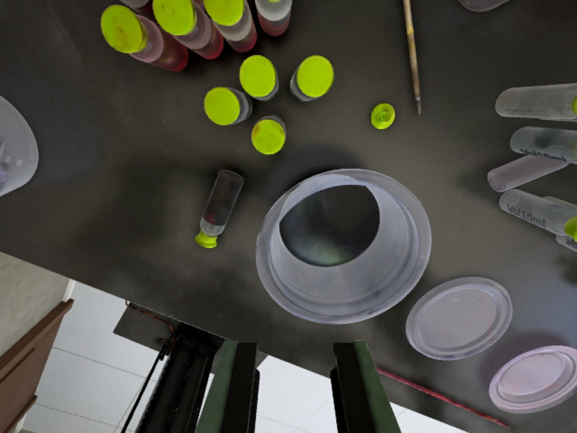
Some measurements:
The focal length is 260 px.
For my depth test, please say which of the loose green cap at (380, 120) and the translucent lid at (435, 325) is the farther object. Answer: the translucent lid
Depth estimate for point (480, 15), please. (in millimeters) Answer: About 162 millimeters from the camera.
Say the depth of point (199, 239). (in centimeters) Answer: Approximately 20 centimeters.
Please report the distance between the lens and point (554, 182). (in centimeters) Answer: Looks like 21 centimeters.
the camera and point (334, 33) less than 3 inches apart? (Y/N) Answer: N
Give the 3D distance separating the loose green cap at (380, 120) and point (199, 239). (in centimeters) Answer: I'd say 15 centimeters.
